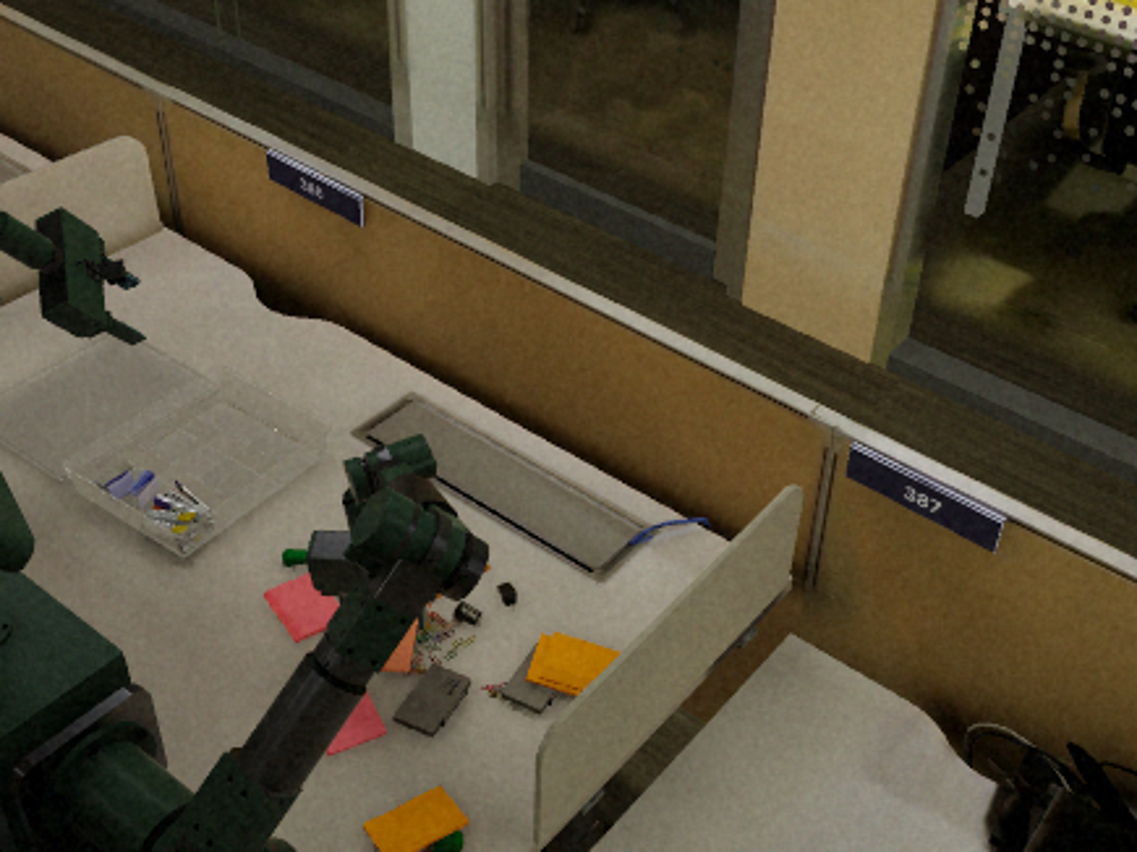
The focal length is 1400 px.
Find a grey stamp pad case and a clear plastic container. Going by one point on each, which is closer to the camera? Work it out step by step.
Grey stamp pad case: pixel (422, 714), depth ≈ 174.9 cm
Clear plastic container: pixel (244, 424), depth ≈ 212.5 cm
Comparison: 174.9 < 212.5
Answer: grey stamp pad case
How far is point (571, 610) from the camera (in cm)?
192.0
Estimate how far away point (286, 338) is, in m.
2.373
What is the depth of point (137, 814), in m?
1.363
